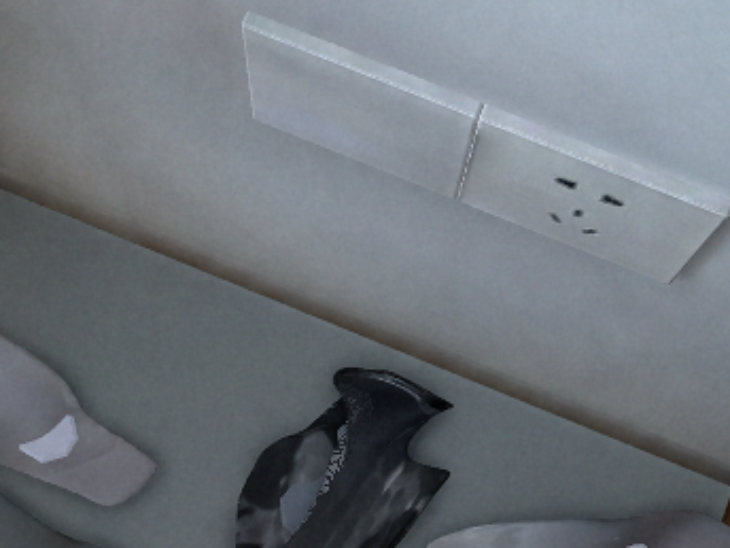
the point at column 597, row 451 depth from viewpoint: 794 millimetres
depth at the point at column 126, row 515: 780 millimetres
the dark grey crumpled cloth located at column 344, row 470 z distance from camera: 780 millimetres
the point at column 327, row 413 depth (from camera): 795 millimetres
